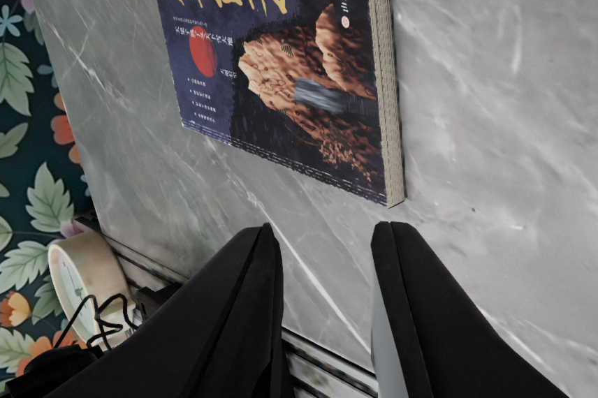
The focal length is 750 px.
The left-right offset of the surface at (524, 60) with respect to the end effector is 7.2 centimeters to the right.
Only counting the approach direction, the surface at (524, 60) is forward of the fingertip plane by 20.4 centimeters.
